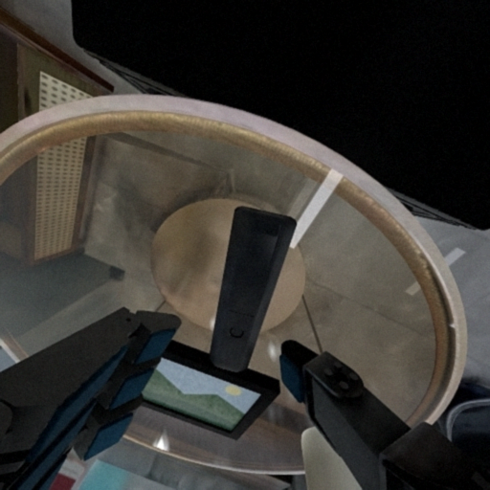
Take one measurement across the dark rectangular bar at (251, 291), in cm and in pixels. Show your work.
Physical size ≈ 4.4 cm
Endpoints: (221, 284), (272, 296)
Size in the image = √((272 - 221)² + (296 - 284)²) = 52 px
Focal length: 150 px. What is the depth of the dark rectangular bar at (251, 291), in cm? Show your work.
Depth = focal length · physical size / size in the image = 150 · 4.4 / 52 = 12.7 cm
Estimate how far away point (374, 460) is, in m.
0.06
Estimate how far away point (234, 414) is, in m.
0.21
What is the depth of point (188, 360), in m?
0.17
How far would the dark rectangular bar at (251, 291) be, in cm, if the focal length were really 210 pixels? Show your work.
Depth = focal length · physical size / size in the image = 210 · 4.4 / 52 = 17.8 cm
